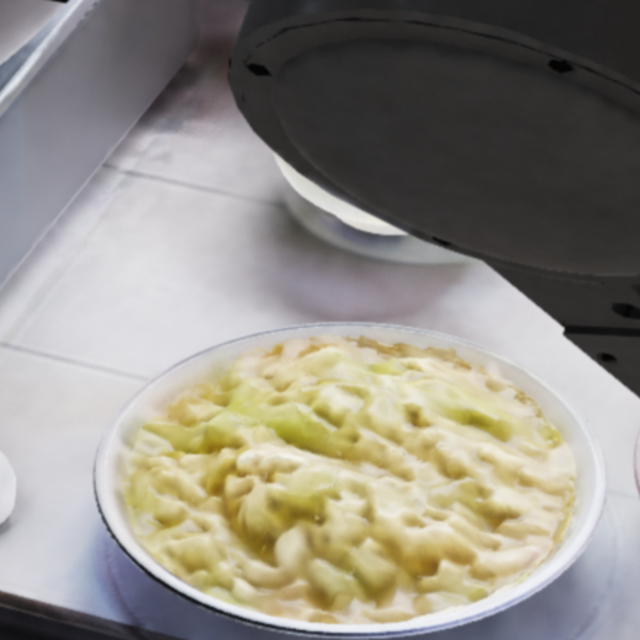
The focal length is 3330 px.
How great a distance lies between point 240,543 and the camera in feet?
3.885

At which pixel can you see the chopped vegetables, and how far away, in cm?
(350,418), 122.1 cm

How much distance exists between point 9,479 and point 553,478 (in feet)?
0.658

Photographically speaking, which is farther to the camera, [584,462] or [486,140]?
[584,462]

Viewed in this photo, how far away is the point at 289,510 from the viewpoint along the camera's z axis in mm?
1179

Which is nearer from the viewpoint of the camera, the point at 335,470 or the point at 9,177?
the point at 335,470

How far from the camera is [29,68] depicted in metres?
1.318

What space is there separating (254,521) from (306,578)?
0.092 feet

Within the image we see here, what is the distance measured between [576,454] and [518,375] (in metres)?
0.049

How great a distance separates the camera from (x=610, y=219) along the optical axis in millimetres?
482

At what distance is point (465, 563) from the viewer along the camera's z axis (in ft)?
3.854

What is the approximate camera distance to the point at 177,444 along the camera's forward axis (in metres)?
1.235

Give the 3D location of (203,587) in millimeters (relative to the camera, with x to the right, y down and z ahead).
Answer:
(-41, 93, 1164)

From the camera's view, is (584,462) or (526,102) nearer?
(526,102)

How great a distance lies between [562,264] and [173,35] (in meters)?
0.972

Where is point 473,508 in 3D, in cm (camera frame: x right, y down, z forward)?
(5.5, 6.8, 119.7)

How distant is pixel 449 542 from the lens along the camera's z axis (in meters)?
1.173

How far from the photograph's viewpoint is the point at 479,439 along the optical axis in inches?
48.26
